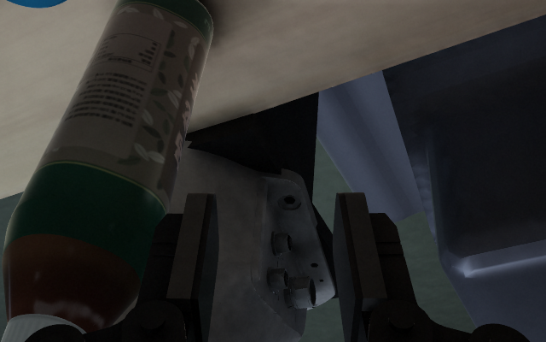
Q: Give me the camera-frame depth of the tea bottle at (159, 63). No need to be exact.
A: 30 centimetres.
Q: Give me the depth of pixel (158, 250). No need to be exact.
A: 15 centimetres.
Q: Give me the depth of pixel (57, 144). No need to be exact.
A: 25 centimetres.
